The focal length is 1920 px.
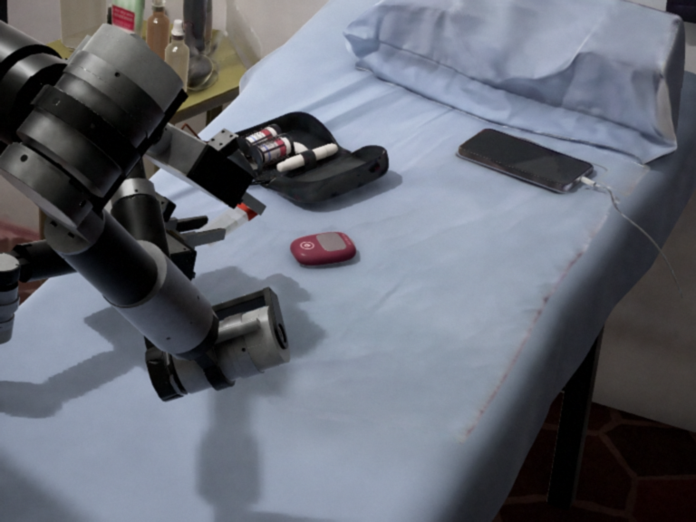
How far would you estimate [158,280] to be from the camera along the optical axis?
170.9 centimetres

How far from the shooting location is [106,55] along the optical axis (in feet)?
5.063

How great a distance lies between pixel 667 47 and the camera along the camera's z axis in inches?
106.33

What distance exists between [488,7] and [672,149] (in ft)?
1.153

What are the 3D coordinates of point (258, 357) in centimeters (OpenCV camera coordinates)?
(-8.7, 9.4, 186.3)

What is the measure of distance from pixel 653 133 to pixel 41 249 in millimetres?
989

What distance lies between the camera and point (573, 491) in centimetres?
315.5

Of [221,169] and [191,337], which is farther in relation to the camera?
[221,169]

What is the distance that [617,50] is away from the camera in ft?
8.794

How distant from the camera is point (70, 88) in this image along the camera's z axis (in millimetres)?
1543

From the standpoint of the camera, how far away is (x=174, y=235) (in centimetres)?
218.1

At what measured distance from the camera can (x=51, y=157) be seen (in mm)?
1561

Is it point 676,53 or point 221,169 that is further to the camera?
point 676,53

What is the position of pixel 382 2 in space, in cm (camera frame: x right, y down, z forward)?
(5.0, -37.2, 275.8)

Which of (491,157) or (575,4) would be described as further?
(575,4)

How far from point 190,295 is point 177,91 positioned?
0.819ft

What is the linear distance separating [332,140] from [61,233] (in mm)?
1039
